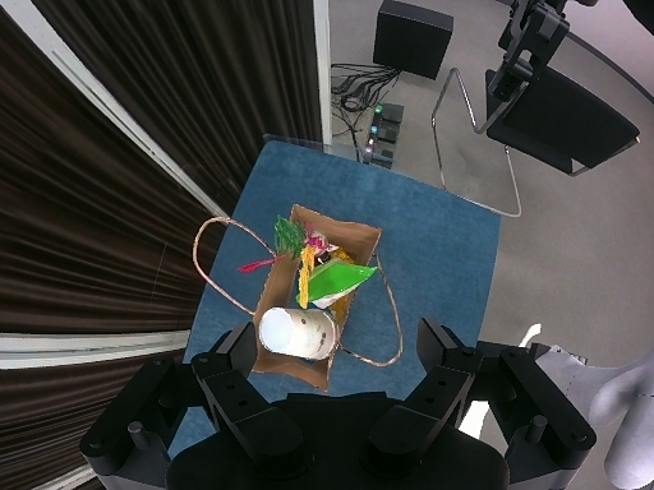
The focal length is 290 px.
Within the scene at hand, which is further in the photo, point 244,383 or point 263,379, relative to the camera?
point 263,379

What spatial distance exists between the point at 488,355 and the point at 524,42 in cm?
79.2

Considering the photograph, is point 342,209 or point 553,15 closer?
point 553,15

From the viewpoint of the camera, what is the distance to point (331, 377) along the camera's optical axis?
53.4cm

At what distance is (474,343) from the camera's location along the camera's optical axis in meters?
0.535

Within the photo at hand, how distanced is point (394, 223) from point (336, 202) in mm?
133

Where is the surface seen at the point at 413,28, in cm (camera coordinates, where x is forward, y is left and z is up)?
(123.8, -48.4, 121.6)

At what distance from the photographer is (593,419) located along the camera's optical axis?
0.268 metres

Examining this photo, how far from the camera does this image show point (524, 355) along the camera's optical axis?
8.5 centimetres

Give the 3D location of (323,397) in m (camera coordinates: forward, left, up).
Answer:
(0.080, 0.001, -0.047)

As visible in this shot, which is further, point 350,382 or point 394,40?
point 394,40

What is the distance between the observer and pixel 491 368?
0.089 meters

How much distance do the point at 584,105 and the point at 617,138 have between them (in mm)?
207

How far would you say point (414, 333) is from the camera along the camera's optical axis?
1.796 ft

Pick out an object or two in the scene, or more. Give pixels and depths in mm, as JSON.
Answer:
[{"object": "colourful feather ornament", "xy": [302, 241], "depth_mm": 345}, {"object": "brown paper bag", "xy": [271, 363], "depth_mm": 361}, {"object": "white paper cups", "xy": [316, 324], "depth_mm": 343}]

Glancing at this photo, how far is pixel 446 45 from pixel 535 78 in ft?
5.300

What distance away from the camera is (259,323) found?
0.334 m

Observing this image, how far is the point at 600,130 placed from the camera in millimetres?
575
